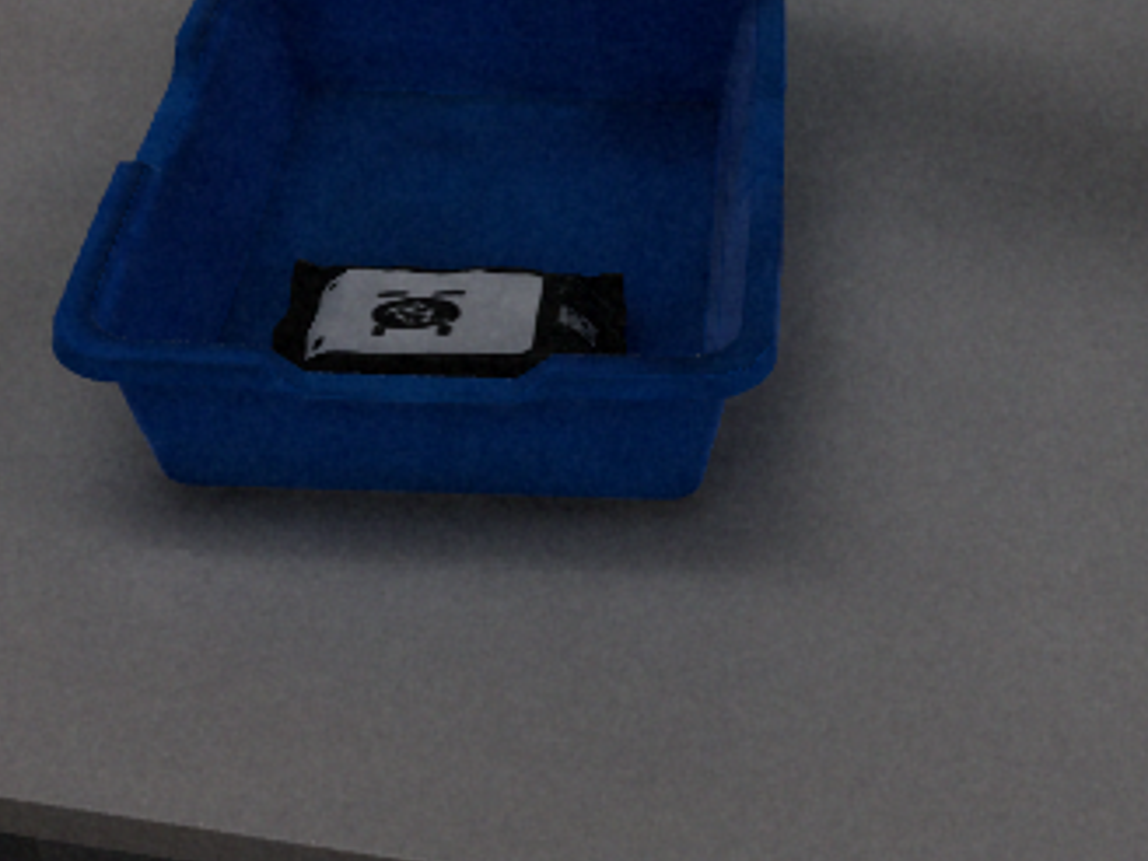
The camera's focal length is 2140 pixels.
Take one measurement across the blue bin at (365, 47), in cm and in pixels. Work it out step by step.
True span ≈ 24.0 cm
Edge pixels: (105, 191), (783, 217)
Span in pixels = sqrt((783 - 105)^2 + (217 - 191)^2) = 678 px
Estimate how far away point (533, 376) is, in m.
0.692
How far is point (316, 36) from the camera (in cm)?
94.9
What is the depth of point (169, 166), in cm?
79.7
